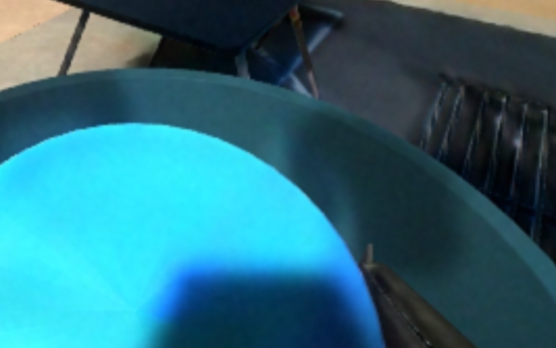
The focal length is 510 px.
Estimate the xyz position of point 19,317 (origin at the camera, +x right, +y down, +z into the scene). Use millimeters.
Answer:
(-44, 25, 84)

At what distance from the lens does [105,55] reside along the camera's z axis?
62.33 inches

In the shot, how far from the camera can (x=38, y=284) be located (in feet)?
0.289

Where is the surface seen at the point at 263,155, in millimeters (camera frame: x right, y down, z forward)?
(-10, -11, 276)

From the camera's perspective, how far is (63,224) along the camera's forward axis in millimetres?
95

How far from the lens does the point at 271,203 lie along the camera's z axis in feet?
0.357

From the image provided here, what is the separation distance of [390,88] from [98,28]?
0.975 metres

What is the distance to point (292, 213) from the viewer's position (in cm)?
10.9

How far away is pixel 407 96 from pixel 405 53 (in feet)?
0.969

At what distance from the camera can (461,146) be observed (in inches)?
58.67

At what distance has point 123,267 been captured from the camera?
0.308 ft

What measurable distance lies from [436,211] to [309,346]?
151mm

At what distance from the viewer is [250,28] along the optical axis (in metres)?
0.853

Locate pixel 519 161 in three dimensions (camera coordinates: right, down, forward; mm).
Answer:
(538, -49, 1438)

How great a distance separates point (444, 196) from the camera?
0.232 meters
